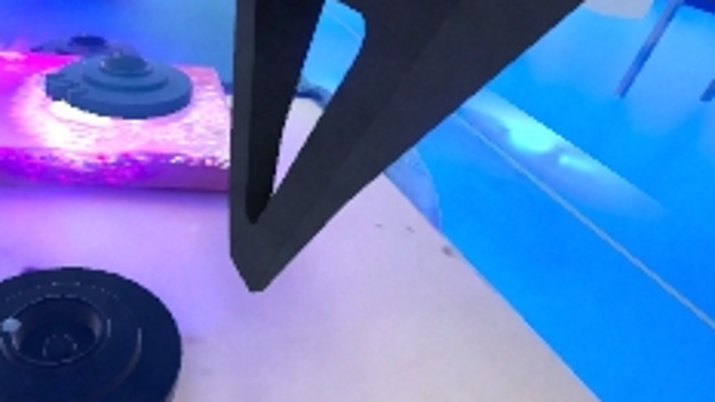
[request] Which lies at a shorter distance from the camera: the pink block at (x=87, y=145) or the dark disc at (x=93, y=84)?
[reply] the pink block
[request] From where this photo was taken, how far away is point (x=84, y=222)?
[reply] approx. 0.140m
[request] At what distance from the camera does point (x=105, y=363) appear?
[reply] approx. 0.091m
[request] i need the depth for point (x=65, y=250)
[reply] approx. 0.127m
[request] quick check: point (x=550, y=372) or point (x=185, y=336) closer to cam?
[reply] point (x=185, y=336)
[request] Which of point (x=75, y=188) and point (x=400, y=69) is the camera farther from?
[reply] point (x=75, y=188)
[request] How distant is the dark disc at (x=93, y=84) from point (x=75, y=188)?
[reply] approx. 0.046m
